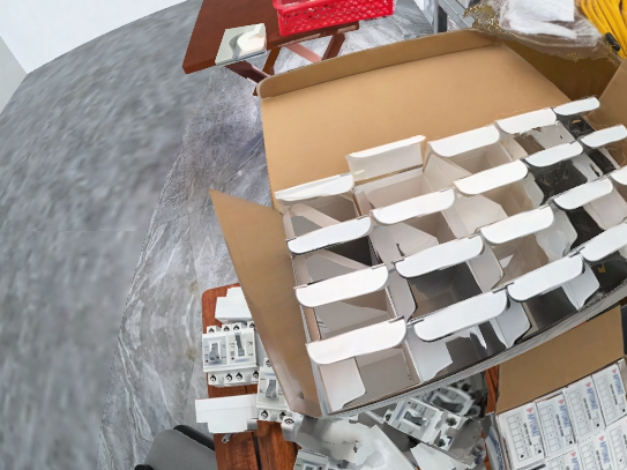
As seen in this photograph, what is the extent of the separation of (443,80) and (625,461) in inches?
16.46

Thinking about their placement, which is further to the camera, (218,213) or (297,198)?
(297,198)

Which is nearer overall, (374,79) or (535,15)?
(535,15)

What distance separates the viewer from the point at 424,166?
264 mm

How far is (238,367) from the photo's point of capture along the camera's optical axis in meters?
0.384

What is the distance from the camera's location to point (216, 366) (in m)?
0.387

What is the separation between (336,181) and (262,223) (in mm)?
57

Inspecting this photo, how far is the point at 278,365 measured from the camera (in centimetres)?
19.1

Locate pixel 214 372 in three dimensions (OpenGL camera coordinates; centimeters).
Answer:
(-11.3, -15.8, -39.6)

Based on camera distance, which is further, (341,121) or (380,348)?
(341,121)

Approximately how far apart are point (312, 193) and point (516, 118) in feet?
0.539

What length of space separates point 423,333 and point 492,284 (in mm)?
64

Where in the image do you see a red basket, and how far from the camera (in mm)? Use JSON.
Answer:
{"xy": [308, 5], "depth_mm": 691}

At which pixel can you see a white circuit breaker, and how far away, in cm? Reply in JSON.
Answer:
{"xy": [419, 411], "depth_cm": 28.8}

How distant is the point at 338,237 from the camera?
8.73 inches

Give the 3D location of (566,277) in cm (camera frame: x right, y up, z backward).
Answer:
(14.2, -2.8, -17.6)

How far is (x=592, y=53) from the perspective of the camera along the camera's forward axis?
21.8cm

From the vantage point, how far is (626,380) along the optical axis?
0.837 ft

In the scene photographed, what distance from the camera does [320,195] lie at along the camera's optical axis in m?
0.245
